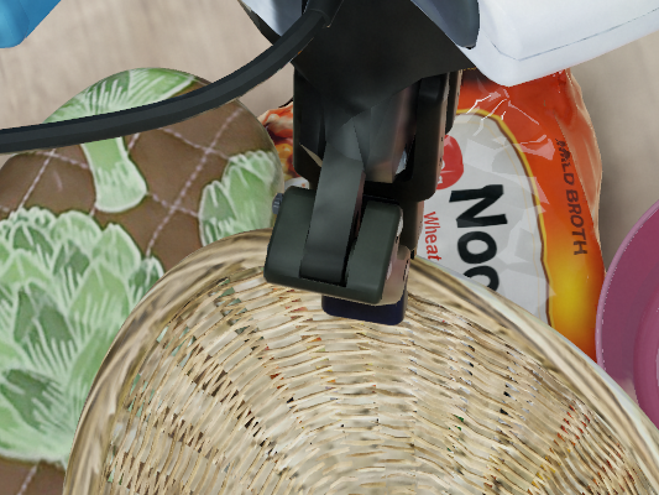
Input: Who's farther from the camera here, point (188, 0) or the wicker basket near (334, 472)?
Output: I'd go with point (188, 0).
Input: How far is point (534, 230) from where the picture was taken?
Output: It's roughly 903 millimeters from the lens.
Input: How long would a straight line from point (547, 170) to the wicker basket near (334, 472) be?
Output: Around 171 millimeters, point to point.
Input: Estimate the true distance between point (510, 285) and point (605, 145).
Output: 76 millimeters or so.
